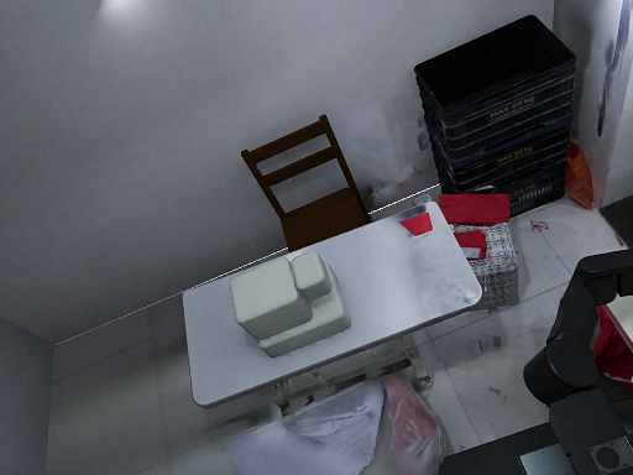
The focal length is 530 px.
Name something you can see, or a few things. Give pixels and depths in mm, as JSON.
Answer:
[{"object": "wooden chair", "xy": [329, 217], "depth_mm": 2547}, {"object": "orange plastic bag", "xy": [579, 179], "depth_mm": 2478}, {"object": "folded red fabric", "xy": [471, 207], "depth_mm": 2369}]

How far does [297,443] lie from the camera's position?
2390 millimetres

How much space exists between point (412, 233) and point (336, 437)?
1.021 meters

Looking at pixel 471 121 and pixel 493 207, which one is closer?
pixel 471 121

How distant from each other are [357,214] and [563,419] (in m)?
1.521

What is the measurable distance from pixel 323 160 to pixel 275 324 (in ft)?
3.219

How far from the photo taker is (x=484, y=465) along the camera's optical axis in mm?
1952

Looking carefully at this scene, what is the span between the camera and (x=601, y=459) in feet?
3.397

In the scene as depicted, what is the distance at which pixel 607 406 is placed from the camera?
1.081 meters

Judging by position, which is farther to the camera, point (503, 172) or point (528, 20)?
point (503, 172)

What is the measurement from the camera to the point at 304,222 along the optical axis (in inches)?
101.60

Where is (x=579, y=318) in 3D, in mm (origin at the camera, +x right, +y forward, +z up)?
(635, 1272, -196)

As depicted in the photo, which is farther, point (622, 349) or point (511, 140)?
point (511, 140)

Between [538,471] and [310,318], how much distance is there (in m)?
0.817

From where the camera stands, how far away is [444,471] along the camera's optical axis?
6.509 ft

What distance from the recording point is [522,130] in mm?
2246

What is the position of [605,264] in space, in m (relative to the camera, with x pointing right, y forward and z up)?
(0.761, 1.386, -0.070)

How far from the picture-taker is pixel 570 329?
4.099 ft
